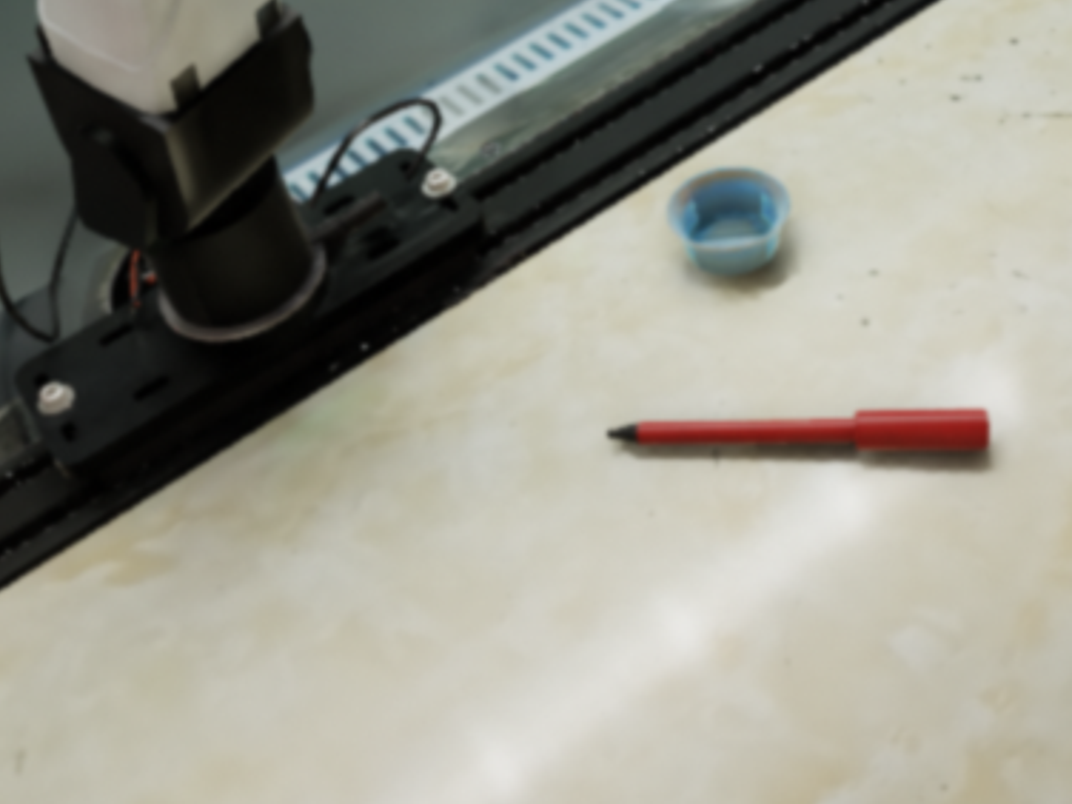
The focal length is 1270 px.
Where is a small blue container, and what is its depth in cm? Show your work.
Location: (711, 212)
Edge pixels: (667, 220), (784, 220)
Size in the image = 784 - 667 = 117 px
Actual size ≈ 4.5 cm
Depth = focal length × actual size / size in the image = 1270 × 4.5 / 117 = 48.8 cm
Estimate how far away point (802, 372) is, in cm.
46.5
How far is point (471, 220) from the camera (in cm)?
52.9
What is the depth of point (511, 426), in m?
0.479
